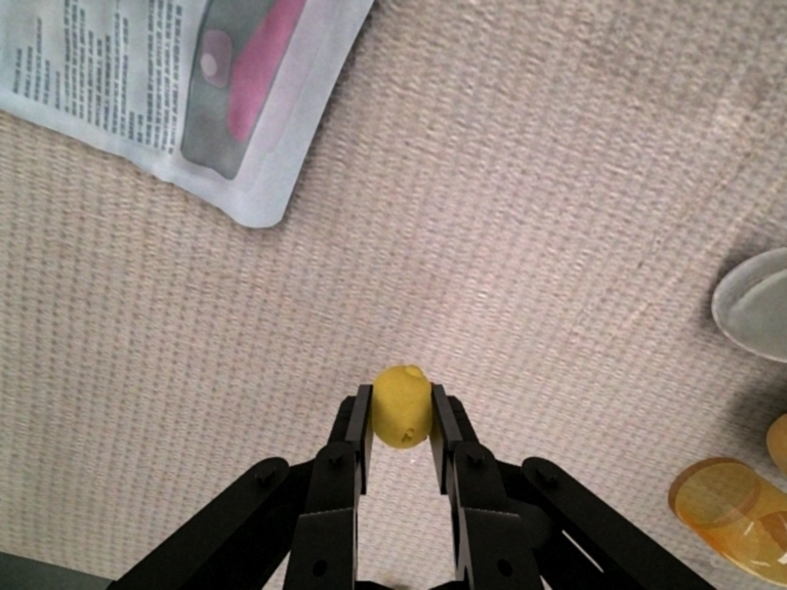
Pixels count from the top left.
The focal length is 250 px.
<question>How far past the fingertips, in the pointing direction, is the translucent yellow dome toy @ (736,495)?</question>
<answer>0.056 m</answer>
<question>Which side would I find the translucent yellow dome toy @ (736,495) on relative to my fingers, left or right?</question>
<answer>right</answer>
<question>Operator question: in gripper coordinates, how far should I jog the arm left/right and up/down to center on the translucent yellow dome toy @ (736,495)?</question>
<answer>right: 0.257 m; down: 0.113 m</answer>
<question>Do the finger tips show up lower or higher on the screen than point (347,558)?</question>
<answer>higher</answer>
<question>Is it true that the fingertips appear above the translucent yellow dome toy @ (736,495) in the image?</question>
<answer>yes</answer>
